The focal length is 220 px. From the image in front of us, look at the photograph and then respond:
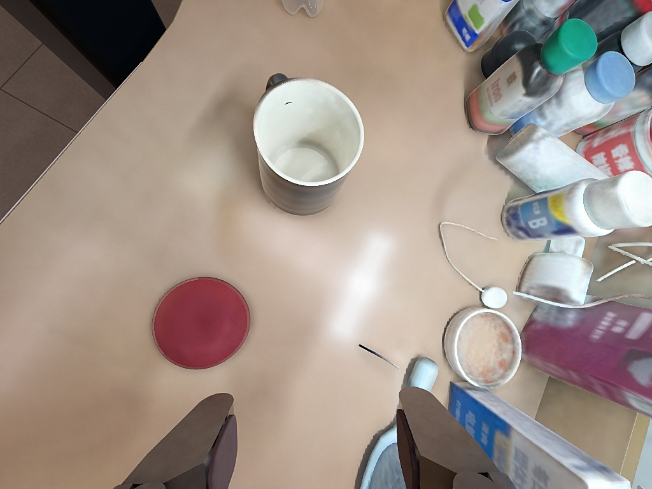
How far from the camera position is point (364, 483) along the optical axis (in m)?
0.237

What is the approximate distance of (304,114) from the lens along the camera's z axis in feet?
0.710

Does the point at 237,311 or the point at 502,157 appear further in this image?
the point at 502,157

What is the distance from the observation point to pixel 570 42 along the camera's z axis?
8.18 inches

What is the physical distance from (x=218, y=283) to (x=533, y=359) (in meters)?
0.388

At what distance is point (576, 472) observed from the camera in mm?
156

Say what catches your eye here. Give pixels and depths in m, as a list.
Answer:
- red round coaster [190, 341]: 0.229 m
- supplement bottle [503, 95]: 0.262 m
- pill bottle blue label [563, 207]: 0.238 m
- small dish [487, 334]: 0.280 m

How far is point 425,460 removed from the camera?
9.3 centimetres

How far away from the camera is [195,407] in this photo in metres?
0.126

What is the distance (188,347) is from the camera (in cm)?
22.8

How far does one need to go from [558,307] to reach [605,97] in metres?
0.244

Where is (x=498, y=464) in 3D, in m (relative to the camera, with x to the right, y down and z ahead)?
(0.160, 0.204, 0.205)

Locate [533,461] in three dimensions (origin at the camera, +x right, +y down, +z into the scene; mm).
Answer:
(169, 177, 180)

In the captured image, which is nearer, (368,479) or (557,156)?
(368,479)

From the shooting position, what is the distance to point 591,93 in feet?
0.803

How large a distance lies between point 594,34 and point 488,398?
0.383 metres

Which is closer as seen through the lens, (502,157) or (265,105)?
(265,105)

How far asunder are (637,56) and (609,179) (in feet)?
0.534
